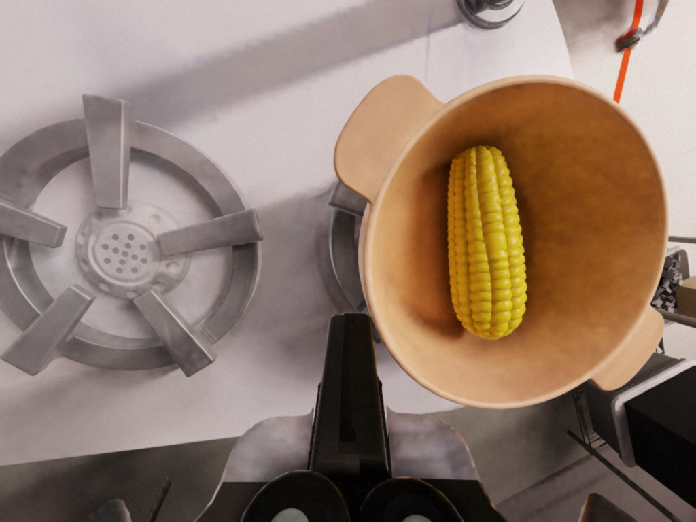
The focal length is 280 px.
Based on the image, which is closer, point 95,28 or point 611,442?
point 95,28

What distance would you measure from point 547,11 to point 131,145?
240 mm

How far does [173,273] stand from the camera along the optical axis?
15.1 centimetres

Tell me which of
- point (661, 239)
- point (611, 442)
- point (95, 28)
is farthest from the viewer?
point (611, 442)

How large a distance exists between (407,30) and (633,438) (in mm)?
1657

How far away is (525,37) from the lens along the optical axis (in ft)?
0.537

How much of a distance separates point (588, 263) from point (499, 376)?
6.9 cm

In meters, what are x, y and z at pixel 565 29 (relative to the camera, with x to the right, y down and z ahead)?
(0.834, -0.889, 1.062)

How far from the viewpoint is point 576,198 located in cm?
12.9

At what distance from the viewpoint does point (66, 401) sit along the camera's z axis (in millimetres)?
161

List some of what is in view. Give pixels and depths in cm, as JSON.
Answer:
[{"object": "yellow corn cob", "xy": [478, 213], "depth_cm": 11.5}, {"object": "stove", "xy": [121, 245], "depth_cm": 14.1}]

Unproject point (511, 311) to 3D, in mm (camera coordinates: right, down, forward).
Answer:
(70, 22, 118)

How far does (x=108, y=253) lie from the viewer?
0.141 meters

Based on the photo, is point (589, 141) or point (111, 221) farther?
point (111, 221)

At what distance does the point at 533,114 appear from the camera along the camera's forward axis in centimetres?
10.8

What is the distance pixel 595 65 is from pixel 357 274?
1575 mm

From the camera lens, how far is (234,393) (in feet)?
0.573

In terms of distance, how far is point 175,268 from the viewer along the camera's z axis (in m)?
0.151
